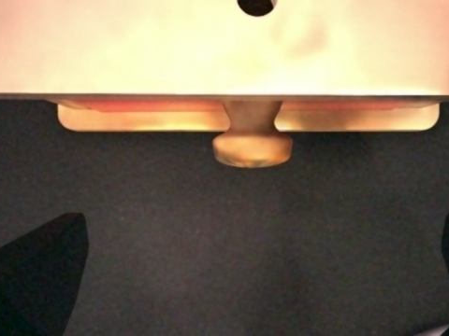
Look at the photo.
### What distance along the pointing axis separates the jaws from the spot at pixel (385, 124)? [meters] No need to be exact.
Looks like 0.09 m.

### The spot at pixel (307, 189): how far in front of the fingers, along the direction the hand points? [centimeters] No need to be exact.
About 9 cm along the axis.

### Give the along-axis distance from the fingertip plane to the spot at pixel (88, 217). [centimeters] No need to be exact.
8 cm in the pointing direction.

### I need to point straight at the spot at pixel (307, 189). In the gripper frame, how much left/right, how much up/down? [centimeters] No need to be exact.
Go 2 cm right and 3 cm down.

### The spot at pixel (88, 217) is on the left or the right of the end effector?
For the spot at pixel (88, 217), it's left.

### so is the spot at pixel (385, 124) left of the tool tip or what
No

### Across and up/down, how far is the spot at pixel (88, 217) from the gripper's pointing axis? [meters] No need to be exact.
Move the gripper 0.07 m left and 0.04 m down.

